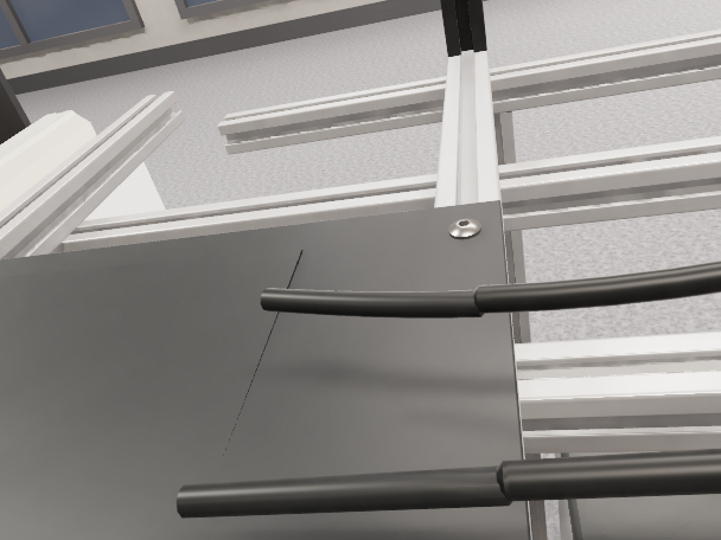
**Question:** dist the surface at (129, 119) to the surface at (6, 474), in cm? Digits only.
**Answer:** 27.0

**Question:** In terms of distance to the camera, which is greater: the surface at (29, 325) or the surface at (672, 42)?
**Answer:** surface at (672, 42)

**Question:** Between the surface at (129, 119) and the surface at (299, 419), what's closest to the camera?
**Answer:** surface at (299, 419)

